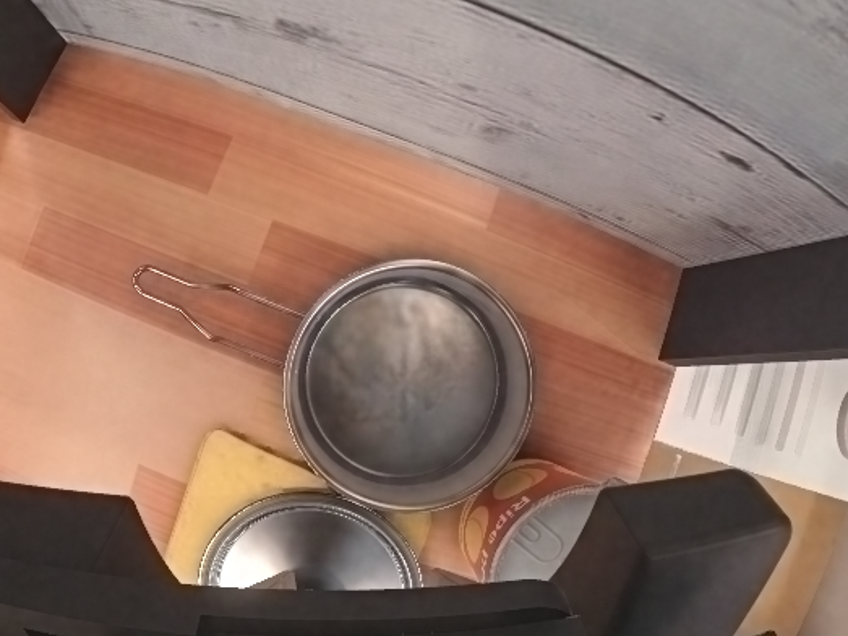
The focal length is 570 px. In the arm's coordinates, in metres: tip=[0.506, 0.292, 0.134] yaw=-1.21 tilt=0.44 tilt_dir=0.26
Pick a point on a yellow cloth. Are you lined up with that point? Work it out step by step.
Yellow cloth: at (253, 469)
Spot straight below the gripper: (351, 508)
Error right in the image ≈ -0.040 m
Error up in the image ≈ 0.016 m
Image right, in the arm's axes = (cos(yaw), sin(yaw)) = (cos(-1.21), sin(-1.21)) = (0.353, -0.936)
Image up, in the arm's axes = (-sin(yaw), cos(yaw)) = (0.936, 0.353)
Move = error right * image right + error up * image up = -0.040 * (0.353, -0.936) + 0.016 * (0.936, 0.353) = (0.001, 0.043) m
New position = tip + move = (0.506, 0.292) + (0.001, 0.043) = (0.507, 0.335) m
Length of the move = sqrt(0.001^2 + 0.043^2) = 0.043 m
Lined up (within 0.02 m)? 0.043 >= 0.02, so no
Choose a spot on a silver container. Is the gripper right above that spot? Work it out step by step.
Silver container: at (443, 404)
Spot straight below the gripper: (351, 508)
Error right in the image ≈ 0.039 m
Error up in the image ≈ 0.042 m
Image right, in the arm's axes = (cos(yaw), sin(yaw)) = (cos(-1.21), sin(-1.21)) = (0.353, -0.936)
Image up, in the arm's axes = (-sin(yaw), cos(yaw)) = (0.936, 0.353)
Move = error right * image right + error up * image up = 0.039 * (0.353, -0.936) + 0.042 * (0.936, 0.353) = (0.053, -0.022) m
New position = tip + move = (0.506, 0.292) + (0.053, -0.022) = (0.559, 0.270) m
Length of the move = sqrt(0.053^2 + (-0.022)^2) = 0.057 m
Lined up (within 0.02 m)? 0.057 >= 0.02, so no
